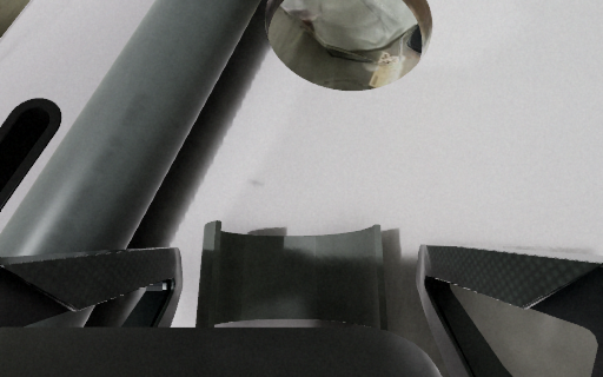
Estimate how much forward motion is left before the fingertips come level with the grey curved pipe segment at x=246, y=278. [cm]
1.0
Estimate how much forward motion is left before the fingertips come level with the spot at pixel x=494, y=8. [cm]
7.5
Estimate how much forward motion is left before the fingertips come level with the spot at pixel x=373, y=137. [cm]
4.3
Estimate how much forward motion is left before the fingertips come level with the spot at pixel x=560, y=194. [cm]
3.1
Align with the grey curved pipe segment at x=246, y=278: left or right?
left
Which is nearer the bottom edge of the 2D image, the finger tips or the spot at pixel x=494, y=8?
the finger tips
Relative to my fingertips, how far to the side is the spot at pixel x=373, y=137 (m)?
right: 0.031
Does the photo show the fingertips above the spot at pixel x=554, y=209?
no
